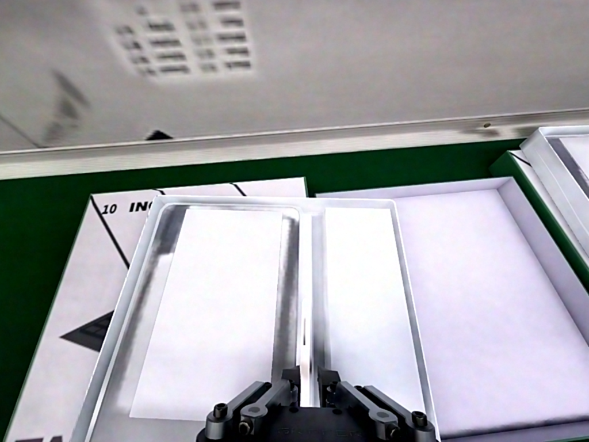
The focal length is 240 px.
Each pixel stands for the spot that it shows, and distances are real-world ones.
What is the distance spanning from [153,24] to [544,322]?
509mm

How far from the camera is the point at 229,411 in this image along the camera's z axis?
0.313ft

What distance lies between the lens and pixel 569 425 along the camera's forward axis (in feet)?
0.72

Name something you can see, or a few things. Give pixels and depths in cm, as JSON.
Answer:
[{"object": "white tray", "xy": [570, 187], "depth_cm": 27.0}]

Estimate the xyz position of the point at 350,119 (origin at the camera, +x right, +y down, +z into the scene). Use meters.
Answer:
(0.082, -0.150, 0.354)

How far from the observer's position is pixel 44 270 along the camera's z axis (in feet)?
0.96

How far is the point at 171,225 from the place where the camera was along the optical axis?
258 mm

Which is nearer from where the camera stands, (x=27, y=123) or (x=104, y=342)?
(x=104, y=342)

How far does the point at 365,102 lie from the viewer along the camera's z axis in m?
0.33

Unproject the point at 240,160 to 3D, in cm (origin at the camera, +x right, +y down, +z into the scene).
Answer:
(-8.3, -9.4, 37.0)

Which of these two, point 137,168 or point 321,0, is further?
point 137,168

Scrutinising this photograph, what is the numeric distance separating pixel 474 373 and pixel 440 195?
0.21 m

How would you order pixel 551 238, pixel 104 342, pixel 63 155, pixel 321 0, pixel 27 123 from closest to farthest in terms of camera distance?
pixel 104 342
pixel 321 0
pixel 551 238
pixel 27 123
pixel 63 155

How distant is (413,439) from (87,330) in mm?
280

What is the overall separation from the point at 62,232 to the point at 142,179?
118 millimetres

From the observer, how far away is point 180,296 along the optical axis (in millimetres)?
223

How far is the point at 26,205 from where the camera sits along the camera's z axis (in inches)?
13.26

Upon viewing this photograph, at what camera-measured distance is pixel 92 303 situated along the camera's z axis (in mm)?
240
